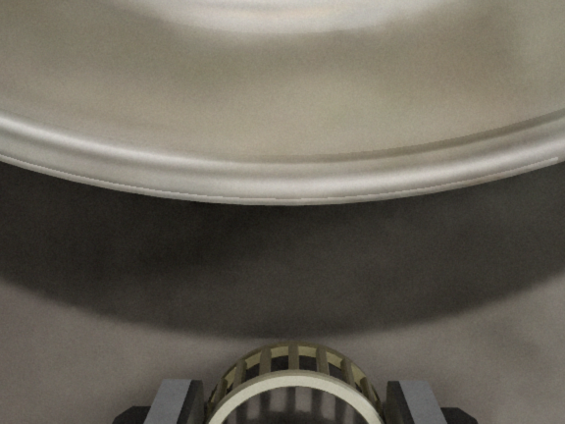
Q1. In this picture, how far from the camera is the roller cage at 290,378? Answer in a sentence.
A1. Along the camera's viewing axis, the roller cage at 290,378 is 140 mm out.

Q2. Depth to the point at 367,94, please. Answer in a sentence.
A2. In this image, the depth of the point at 367,94 is roughly 126 mm.

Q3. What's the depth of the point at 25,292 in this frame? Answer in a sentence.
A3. The distance from the camera to the point at 25,292 is 162 mm.

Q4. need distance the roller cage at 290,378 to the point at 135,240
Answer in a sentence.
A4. The distance separating the roller cage at 290,378 and the point at 135,240 is roughly 42 mm.

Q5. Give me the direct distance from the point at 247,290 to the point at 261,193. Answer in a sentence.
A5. In the real scene, the point at 247,290 and the point at 261,193 are separated by 54 mm, point to point.

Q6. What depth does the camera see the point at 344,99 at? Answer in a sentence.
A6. The distance between the lens and the point at 344,99 is 126 mm.

